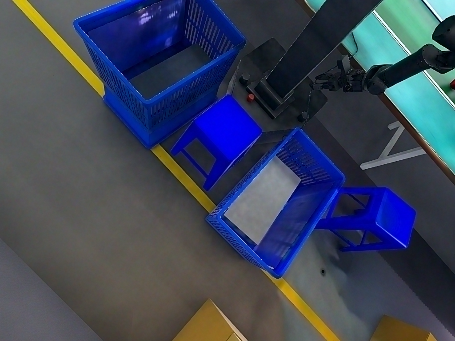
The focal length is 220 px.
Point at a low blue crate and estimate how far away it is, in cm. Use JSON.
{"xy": [204, 105], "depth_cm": 146.6}
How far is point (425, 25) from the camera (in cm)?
134.2
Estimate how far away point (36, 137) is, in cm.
117.7
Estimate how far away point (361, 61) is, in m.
1.06
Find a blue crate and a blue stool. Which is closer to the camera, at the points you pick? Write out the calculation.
Blue crate: at (120, 42), depth ~ 103.2 cm
Blue stool: at (394, 234), depth ~ 119.0 cm
Compare the depths: 103.2 < 119.0
Closer: blue crate
